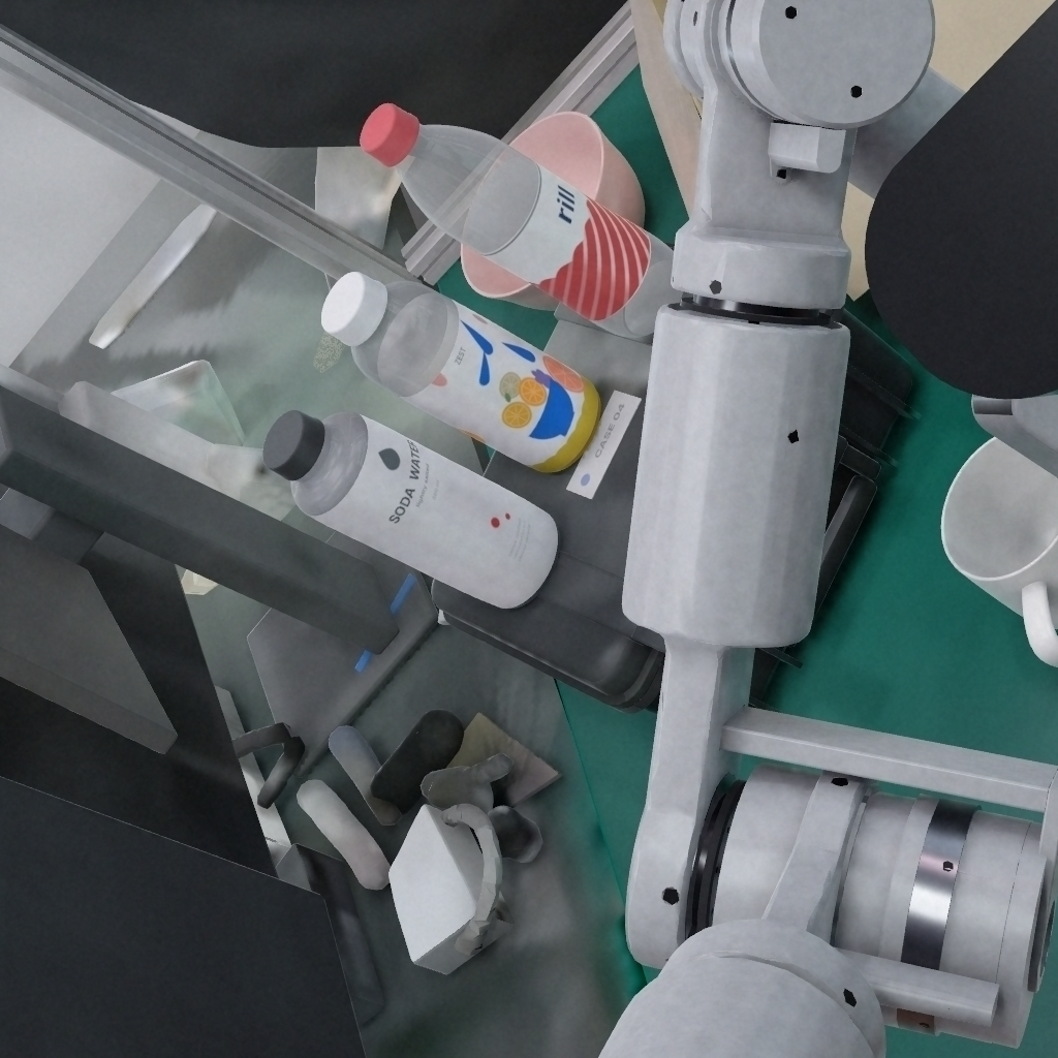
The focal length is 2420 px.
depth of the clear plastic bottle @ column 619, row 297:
1.4 m
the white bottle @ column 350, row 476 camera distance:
1.3 m
